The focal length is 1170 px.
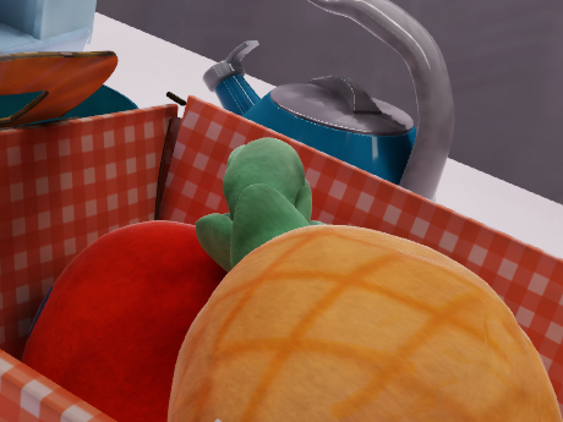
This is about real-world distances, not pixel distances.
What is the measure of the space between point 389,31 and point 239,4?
0.929 meters

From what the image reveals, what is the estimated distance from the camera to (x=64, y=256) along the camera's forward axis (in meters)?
0.377

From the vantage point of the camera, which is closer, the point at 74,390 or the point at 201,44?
the point at 74,390

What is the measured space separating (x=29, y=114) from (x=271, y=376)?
0.178 m

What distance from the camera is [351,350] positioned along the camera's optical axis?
208mm

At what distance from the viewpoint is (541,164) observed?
4.080 ft

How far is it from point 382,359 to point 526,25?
1.073 metres

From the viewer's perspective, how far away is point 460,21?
4.184 ft

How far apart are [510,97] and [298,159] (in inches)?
37.99

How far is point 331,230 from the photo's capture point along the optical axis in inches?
9.77

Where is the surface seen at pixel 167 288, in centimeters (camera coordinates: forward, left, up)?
(33.4, 3.2, -2.2)

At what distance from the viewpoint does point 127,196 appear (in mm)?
400

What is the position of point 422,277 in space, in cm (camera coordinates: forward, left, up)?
(22.9, -2.8, -1.3)

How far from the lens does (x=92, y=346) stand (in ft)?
1.078

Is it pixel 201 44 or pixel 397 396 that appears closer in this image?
pixel 397 396

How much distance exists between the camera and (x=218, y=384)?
217mm

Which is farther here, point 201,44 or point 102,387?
point 201,44
